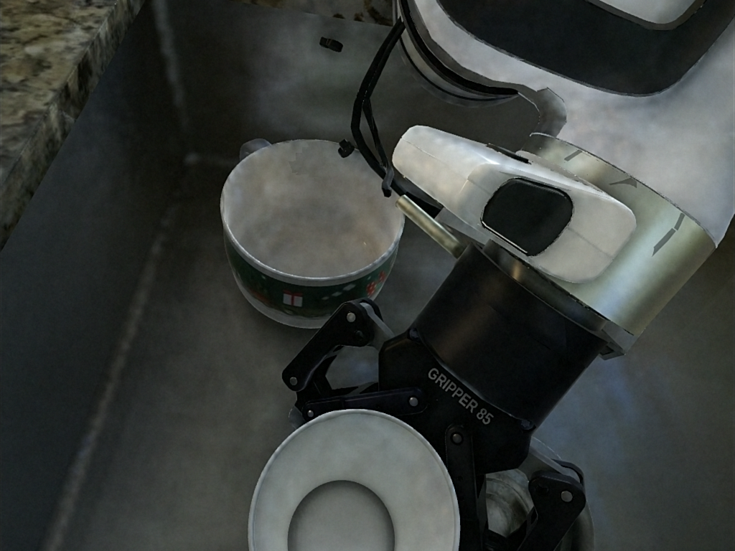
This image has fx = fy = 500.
measured depth of the point at (99,176)	0.291 m.
point-to-point distance the point at (728,24)–the point at (13,432)	0.330 m.
lens-to-point at (87,541) distance	0.281 m.
lens-to-point at (718,348) distance	0.414 m.
farther one between the point at (255,276) and the point at (13,432)	The point at (255,276).
the point at (621,370) z distance from camera	0.390 m.
sensor-to-point at (728,24) distance	0.161 m.
